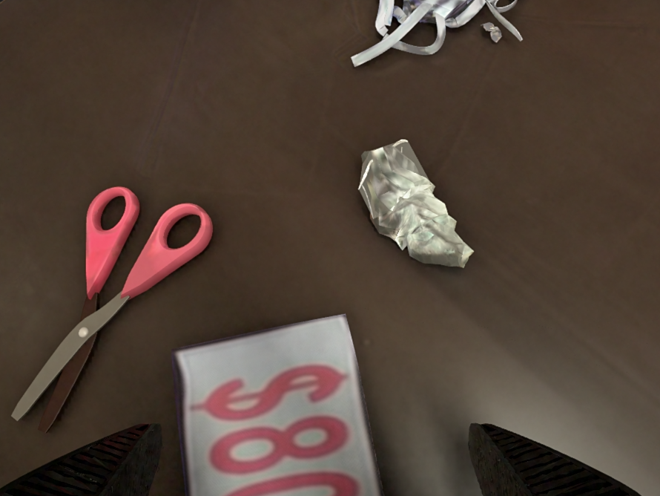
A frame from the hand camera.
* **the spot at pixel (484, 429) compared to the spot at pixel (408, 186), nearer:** the spot at pixel (484, 429)
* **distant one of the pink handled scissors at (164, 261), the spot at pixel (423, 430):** the pink handled scissors at (164, 261)
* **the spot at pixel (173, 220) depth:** 31.1 cm
